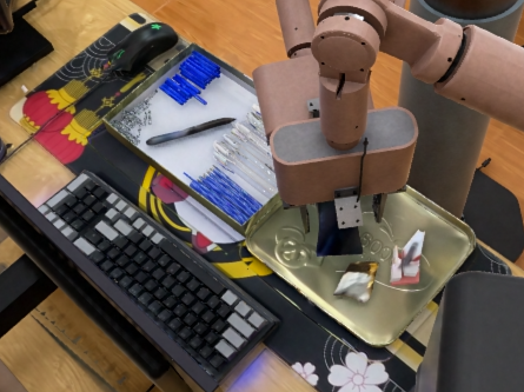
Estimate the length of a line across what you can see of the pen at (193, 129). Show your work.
Real size ≈ 14.3 cm
Edges: (146, 143), (234, 118)
Size in pixels = √((234 − 146)² + (143 − 118)²) = 91 px
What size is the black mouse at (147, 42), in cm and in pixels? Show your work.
Real size ≈ 12.6 cm
Edges: (110, 68), (170, 27)
Size in pixels = √((170 − 110)² + (68 − 27)²) = 73 px
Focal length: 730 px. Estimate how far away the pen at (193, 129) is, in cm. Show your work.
Depth = focal length × real size ÷ size in pixels = 730 × 14.3 ÷ 91 = 114.7 cm
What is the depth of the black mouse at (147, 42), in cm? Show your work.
Depth = focal length × real size ÷ size in pixels = 730 × 12.6 ÷ 73 = 126.0 cm
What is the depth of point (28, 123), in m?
1.21
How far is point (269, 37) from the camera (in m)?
2.24
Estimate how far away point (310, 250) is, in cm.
102.3
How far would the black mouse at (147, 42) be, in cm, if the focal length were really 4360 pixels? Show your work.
Depth = focal length × real size ÷ size in pixels = 4360 × 12.6 ÷ 73 = 752.5 cm
